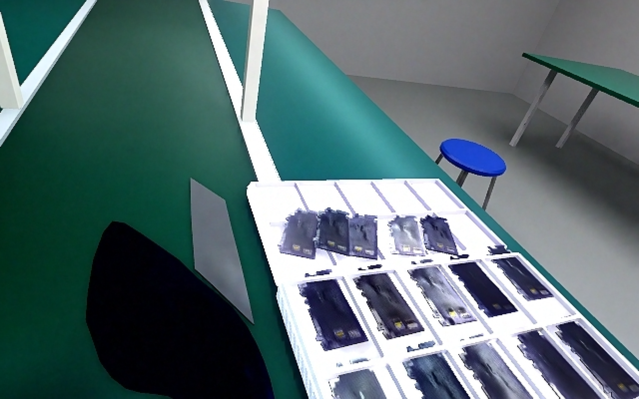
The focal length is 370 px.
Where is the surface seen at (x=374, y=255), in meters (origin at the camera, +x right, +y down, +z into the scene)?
(0.082, 0.083, 0.545)

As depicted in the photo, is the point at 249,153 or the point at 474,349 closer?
the point at 474,349

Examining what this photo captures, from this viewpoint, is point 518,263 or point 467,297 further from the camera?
point 518,263

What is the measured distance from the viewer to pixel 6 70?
0.66 m

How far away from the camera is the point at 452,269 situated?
55.5 centimetres

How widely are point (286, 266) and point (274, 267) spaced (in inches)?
0.65

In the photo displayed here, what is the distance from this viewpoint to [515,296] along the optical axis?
0.53 m

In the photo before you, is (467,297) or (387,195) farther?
(387,195)

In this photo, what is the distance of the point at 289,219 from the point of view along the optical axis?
1.857ft

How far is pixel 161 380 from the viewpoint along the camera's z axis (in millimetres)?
370

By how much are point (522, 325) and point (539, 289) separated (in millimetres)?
94

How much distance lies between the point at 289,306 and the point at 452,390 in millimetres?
199

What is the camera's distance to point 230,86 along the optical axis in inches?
40.50

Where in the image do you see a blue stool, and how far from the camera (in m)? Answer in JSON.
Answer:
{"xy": [480, 162], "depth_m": 1.714}

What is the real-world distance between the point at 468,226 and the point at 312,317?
0.38 meters

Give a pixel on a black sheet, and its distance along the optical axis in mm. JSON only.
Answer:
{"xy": [217, 357], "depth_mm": 400}

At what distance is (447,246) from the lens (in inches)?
23.44

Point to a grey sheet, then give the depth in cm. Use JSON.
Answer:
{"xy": [225, 265], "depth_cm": 50.8}

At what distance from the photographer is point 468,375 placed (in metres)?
0.41

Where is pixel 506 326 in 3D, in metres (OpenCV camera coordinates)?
(0.247, 0.168, 0.489)
